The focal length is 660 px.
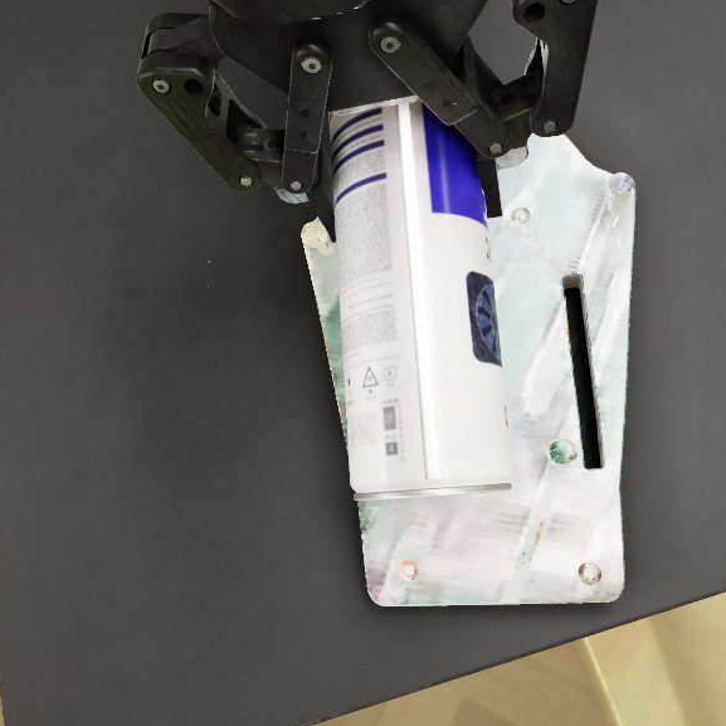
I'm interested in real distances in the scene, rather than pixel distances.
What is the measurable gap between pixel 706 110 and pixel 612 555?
0.248 metres

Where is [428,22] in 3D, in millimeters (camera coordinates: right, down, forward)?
(19, -98, 191)

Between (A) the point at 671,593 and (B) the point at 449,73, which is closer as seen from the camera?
(B) the point at 449,73

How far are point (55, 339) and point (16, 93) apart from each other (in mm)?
206

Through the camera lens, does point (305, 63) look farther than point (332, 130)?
No

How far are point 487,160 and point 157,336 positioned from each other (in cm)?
26.6

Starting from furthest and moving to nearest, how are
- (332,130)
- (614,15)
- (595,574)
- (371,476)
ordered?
(614,15), (595,574), (332,130), (371,476)

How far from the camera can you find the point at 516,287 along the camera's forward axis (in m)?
0.351

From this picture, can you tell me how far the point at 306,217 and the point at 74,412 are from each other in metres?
0.196

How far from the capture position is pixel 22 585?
417 millimetres

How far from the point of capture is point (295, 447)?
388mm

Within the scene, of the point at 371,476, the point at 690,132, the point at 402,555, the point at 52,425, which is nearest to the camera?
the point at 371,476

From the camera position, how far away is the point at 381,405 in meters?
0.227

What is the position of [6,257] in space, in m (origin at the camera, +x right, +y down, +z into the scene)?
(-0.253, -0.075, 0.480)

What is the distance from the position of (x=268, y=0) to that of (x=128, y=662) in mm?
364

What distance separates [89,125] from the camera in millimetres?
486

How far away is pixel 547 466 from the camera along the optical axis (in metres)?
0.327

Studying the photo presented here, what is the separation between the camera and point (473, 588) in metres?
0.324

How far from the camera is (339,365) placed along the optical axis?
14.54 inches

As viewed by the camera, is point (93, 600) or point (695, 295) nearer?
point (695, 295)

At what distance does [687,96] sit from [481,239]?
0.699 ft

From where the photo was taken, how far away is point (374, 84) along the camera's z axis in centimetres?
21.1

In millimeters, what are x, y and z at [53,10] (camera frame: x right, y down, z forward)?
(-239, -272, 522)
